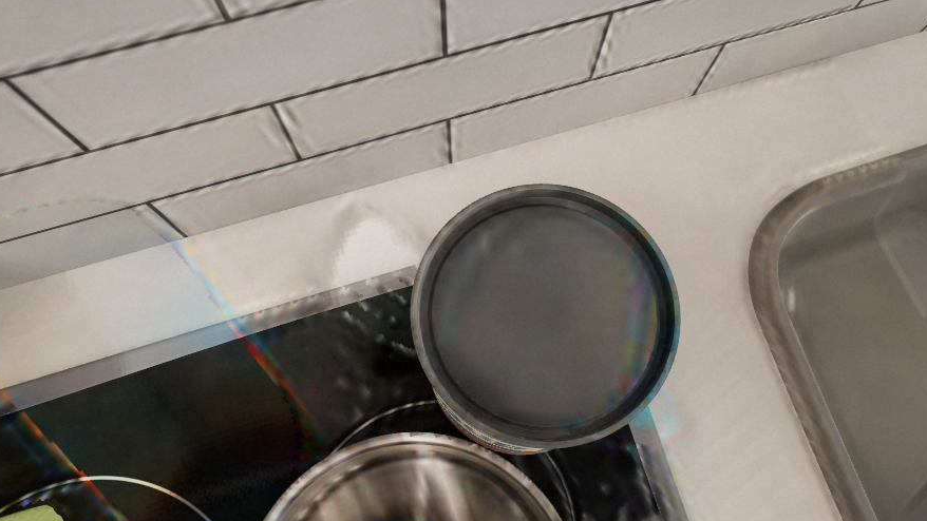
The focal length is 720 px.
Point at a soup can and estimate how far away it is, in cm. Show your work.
Position in the image: (540, 358)
Edge pixels: (502, 188), (587, 442)
Apparent size = √((587 − 502)² + (442 − 188)²) = 268 px
Physical size ≈ 6.4 cm
Distance from the camera = focal length × physical size ÷ apparent size = 720 × 6.4 ÷ 268 = 17.2 cm
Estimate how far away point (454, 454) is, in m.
0.233
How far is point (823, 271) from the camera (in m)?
0.320
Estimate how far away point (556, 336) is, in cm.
17.2
